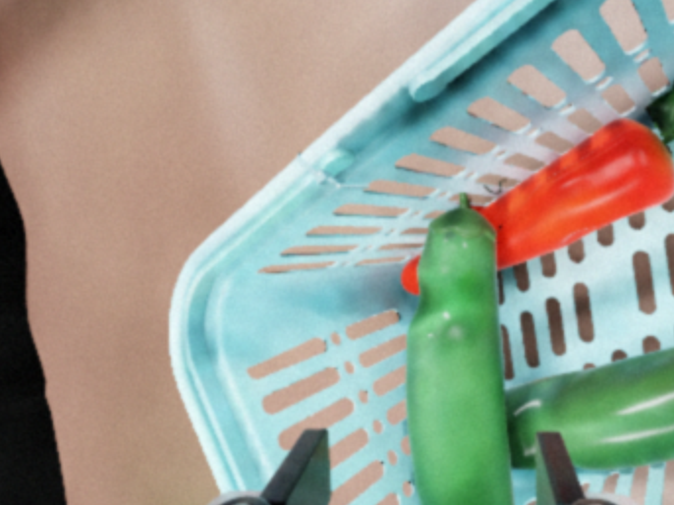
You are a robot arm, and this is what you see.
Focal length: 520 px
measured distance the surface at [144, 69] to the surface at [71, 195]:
16.5 cm.
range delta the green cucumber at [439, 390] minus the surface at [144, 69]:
-25.3 cm.
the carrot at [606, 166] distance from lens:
20.5 cm.
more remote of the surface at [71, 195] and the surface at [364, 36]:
The surface at [71, 195].
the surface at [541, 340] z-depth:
27.7 cm.
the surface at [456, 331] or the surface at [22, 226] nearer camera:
The surface at [456, 331].
